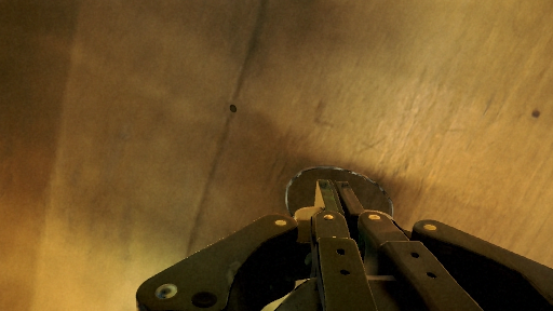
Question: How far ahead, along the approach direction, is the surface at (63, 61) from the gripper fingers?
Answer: 6mm.

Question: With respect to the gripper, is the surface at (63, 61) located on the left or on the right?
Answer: Left.

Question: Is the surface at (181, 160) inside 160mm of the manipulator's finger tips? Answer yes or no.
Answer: Yes.

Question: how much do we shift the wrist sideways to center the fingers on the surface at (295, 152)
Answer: Left 17mm.

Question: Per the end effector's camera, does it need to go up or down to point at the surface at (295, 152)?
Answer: Up.

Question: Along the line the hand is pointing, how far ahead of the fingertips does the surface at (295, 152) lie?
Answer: 5mm.

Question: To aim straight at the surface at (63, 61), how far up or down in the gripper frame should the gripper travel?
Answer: Up 67mm.

